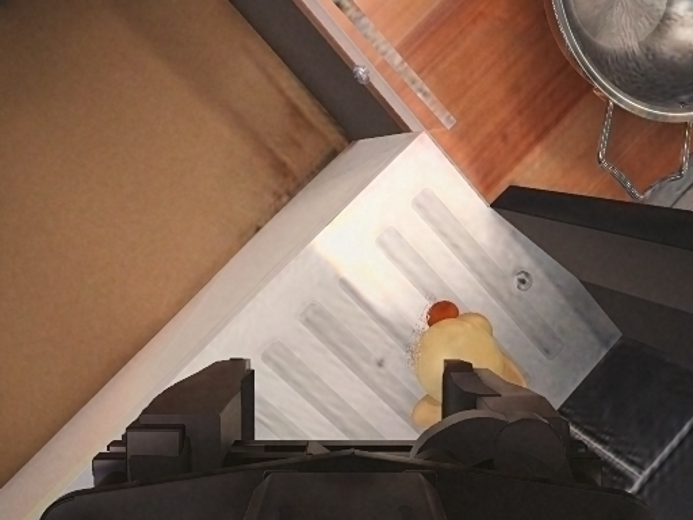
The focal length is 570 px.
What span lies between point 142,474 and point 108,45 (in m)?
0.211

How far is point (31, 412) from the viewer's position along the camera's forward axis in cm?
26.7

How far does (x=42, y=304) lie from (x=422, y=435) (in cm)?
22.0

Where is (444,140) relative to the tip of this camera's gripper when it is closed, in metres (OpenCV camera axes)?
(0.033, -0.082, 0.038)

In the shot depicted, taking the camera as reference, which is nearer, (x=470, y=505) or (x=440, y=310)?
(x=470, y=505)

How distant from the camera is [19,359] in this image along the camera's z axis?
0.262 metres

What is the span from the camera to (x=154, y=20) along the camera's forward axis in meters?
0.253

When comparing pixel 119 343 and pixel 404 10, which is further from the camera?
pixel 119 343

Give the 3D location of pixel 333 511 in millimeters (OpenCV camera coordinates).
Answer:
(-2, 34, 77)

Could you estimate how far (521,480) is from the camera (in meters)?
0.092

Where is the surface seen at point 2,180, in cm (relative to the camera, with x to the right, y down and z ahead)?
(-15.0, -3.5, 24.9)

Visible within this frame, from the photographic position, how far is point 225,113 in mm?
267

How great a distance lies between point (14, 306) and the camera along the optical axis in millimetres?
258

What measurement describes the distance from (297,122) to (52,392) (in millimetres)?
172

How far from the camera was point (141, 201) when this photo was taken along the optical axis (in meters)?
0.266

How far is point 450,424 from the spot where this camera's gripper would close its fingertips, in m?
0.060

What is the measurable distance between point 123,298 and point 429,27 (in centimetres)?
18.2

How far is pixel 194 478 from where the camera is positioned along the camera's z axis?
9.2 centimetres

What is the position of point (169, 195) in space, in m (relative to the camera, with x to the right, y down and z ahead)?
(-0.083, -0.030, 0.269)

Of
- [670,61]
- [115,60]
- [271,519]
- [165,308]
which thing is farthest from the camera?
[165,308]

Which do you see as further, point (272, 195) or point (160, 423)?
point (272, 195)

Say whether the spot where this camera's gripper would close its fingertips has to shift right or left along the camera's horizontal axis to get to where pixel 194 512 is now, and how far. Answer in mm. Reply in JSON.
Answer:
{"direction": "left", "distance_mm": 24}

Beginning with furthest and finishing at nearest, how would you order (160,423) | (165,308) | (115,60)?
(165,308)
(115,60)
(160,423)

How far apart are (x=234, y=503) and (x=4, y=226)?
21.5 centimetres

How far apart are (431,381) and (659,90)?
12.9 cm

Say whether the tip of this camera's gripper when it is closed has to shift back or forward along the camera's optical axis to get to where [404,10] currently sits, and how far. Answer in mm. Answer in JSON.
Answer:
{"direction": "forward", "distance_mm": 28}

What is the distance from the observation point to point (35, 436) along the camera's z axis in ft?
0.884
